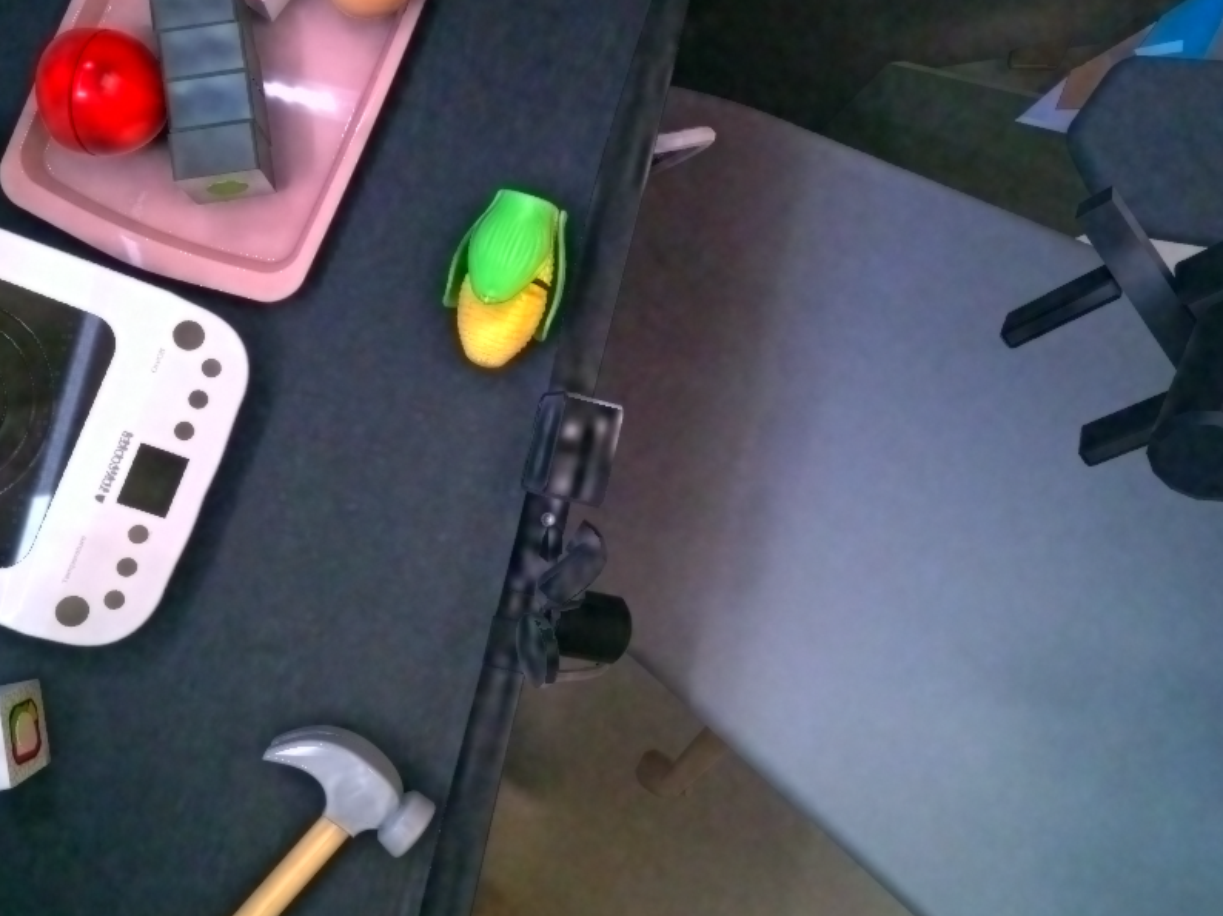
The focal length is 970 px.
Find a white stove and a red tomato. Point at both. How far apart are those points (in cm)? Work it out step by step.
White stove: at (39, 362), depth ≈ 41.1 cm
Red tomato: at (128, 103), depth ≈ 40.7 cm
Offset across the image ≈ 11.6 cm
Depth offset = 41.1 − 40.7 = 0.4 cm
Straight-line distance = √(offset across the image² + depth offset²) = √(11.6² + 0.4²) = 11.6 cm
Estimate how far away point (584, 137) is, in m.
0.46
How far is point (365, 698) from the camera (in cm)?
43.6
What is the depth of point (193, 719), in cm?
43.2
